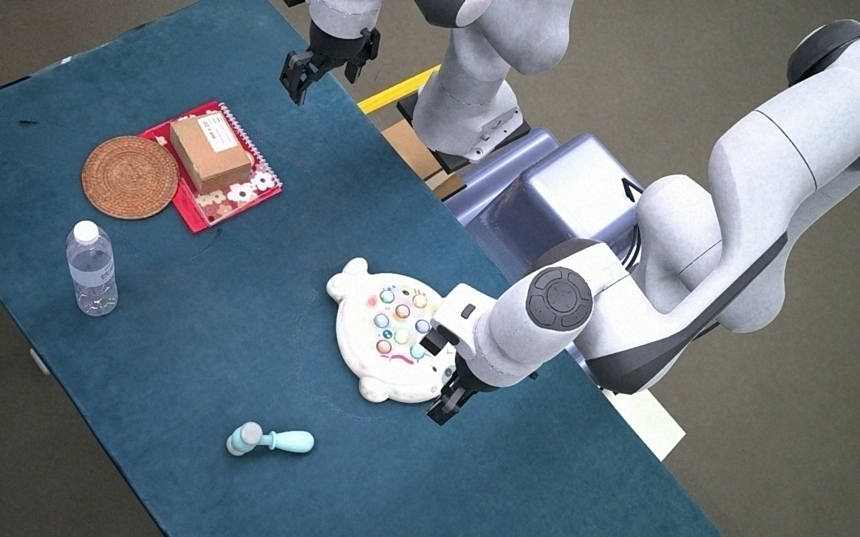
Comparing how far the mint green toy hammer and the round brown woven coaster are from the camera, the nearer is the mint green toy hammer.
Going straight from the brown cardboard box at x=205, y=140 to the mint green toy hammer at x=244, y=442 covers 0.5m.
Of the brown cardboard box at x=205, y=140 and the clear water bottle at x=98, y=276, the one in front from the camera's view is the clear water bottle.
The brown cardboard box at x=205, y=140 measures 0.1m across.
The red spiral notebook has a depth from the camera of 1.5m.
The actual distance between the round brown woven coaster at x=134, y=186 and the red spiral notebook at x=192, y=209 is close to 0.1m.
